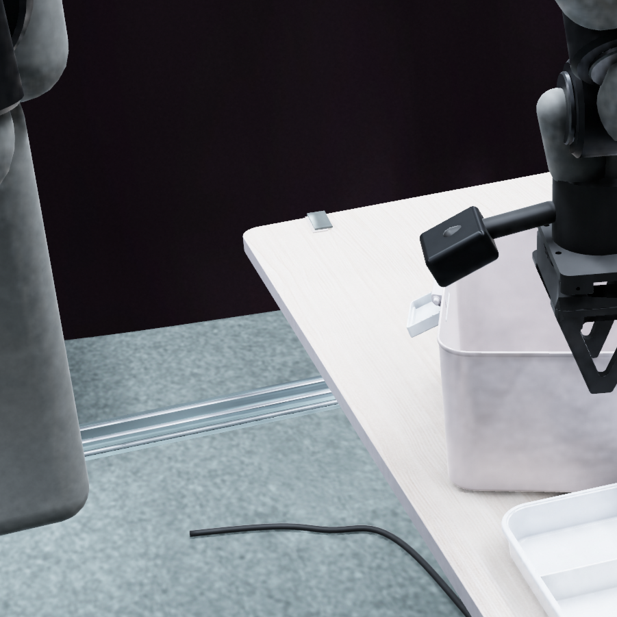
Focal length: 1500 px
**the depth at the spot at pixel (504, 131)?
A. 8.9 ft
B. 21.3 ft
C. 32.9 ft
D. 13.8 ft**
A

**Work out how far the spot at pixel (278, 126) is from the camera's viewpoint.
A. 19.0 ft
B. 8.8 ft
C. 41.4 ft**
B

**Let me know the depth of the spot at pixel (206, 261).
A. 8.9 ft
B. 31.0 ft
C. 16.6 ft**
A

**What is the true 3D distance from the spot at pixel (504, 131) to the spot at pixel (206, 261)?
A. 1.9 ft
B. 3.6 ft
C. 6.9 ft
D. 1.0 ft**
A

